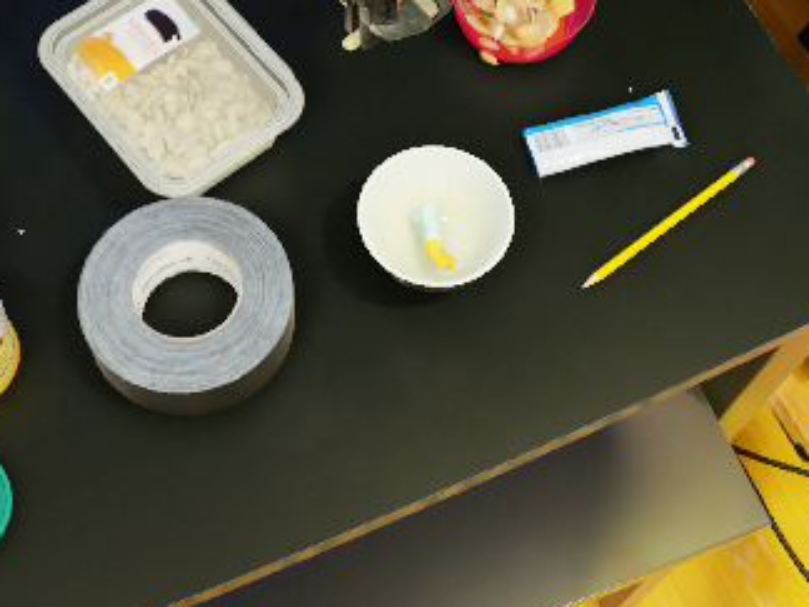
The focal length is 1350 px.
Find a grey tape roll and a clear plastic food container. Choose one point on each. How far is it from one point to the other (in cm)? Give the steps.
Grey tape roll: pixel (136, 246), depth ~ 99.1 cm
Clear plastic food container: pixel (193, 61), depth ~ 104.8 cm
Difference across the image ~ 14.5 cm
Depth difference = 104.8 - 99.1 = 5.7 cm
Total distance = sqrt(difference across the image**2 + depth difference**2) = sqrt(14.5**2 + 5.7**2) = 15.6 cm
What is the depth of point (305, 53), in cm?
113.2
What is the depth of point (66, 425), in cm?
97.6
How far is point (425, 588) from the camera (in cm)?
120.6
